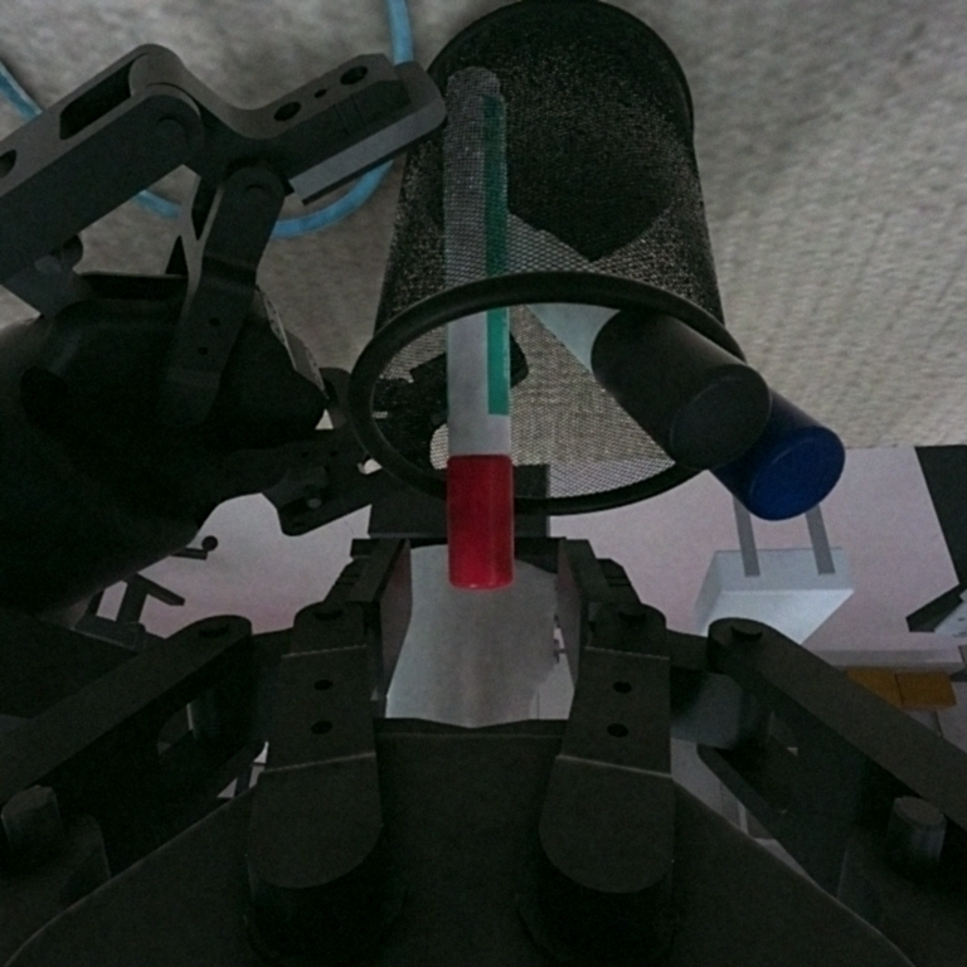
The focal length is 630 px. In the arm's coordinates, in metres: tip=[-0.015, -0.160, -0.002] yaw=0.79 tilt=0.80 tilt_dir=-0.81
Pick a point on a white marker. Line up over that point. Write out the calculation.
White marker: pixel (490, 409)
Spot straight below the gripper: (486, 530)
Gap right in the image ≈ 0.001 m
Gap up in the image ≈ 0.015 m
Image right, in the arm's axes = (cos(yaw), sin(yaw)) = (cos(0.79), sin(0.79)) = (0.704, 0.710)
Image up, in the arm's axes = (-sin(yaw), cos(yaw)) = (-0.710, 0.704)
Move = gap right · image right + gap up · image up = 0.001 · (0.704, 0.710) + 0.015 · (-0.710, 0.704) = (-0.010, 0.011) m
Goal = tip + move = (-0.015, -0.160) + (-0.010, 0.011) = (-0.025, -0.149) m
Length of the move = √((-0.010)² + 0.011²) = 0.015 m
Lined up to begin with (within 0.02 m)? 0.015 < 0.02, so yes
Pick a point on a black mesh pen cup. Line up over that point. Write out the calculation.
Black mesh pen cup: pixel (650, 112)
Spot straight below the gripper: (486, 530)
Gap right in the image ≈ 0.035 m
Gap up in the image ≈ 0.061 m
Image right, in the arm's axes = (cos(yaw), sin(yaw)) = (cos(0.79), sin(0.79)) = (0.704, 0.710)
Image up, in the arm's axes = (-sin(yaw), cos(yaw)) = (-0.710, 0.704)
Move = gap right · image right + gap up · image up = 0.035 · (0.704, 0.710) + 0.061 · (-0.710, 0.704) = (-0.019, 0.068) m
Goal = tip + move = (-0.015, -0.160) + (-0.019, 0.068) = (-0.034, -0.092) m
Length of the move = √((-0.019)² + 0.068²) = 0.071 m
Lined up to begin with (within 0.02 m)? 0.071 ≥ 0.02, so no
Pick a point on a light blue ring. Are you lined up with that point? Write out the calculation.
Light blue ring: pixel (294, 227)
Spot straight below the gripper: (486, 530)
Gap right in the image ≈ -0.076 m
Gap up in the image ≈ -0.009 m, after correcting for the viewing angle (in raw pixels, the point is above the landing spot)
Image right, in the arm's axes = (cos(yaw), sin(yaw)) = (cos(0.79), sin(0.79)) = (0.704, 0.710)
Image up, in the arm's axes = (-sin(yaw), cos(yaw)) = (-0.710, 0.704)
Move = gap right · image right + gap up · image up = -0.076 · (0.704, 0.710) + (-0.009) · (-0.710, 0.704) = (-0.047, -0.060) m
Goal = tip + move = (-0.015, -0.160) + (-0.047, -0.060) = (-0.062, -0.220) m
Length of the move = √((-0.047)² + (-0.060)²) = 0.076 m
Lined up (within 0.02 m)? 0.076 ≥ 0.02, so no
